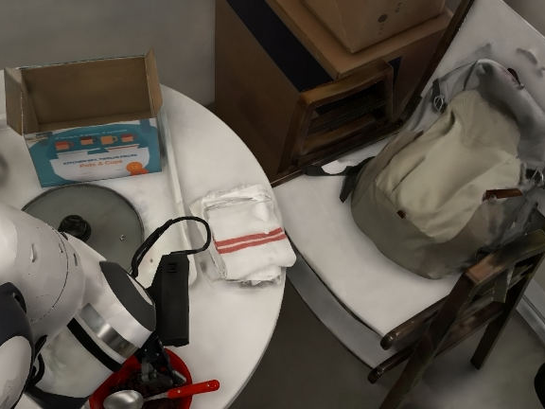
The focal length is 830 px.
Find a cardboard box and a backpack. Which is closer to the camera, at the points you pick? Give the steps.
Cardboard box: pixel (81, 132), depth ≈ 148.2 cm
Backpack: pixel (448, 164), depth ≈ 167.0 cm
Depths: 148.2 < 167.0
Answer: cardboard box
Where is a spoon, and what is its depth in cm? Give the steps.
Location: (121, 399)
Edges: (103, 402), (217, 389)
Size in pixels = √((217 − 103)² + (402 − 389)²) = 115 px
Physical size ≈ 19.1 cm
Depth = focal length × physical size ÷ size in pixels = 830 × 19.1 ÷ 115 = 137.9 cm
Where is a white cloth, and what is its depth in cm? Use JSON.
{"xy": [270, 275], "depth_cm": 147.8}
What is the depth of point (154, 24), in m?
2.191
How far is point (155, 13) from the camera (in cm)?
216.4
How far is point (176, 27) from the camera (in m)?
2.248
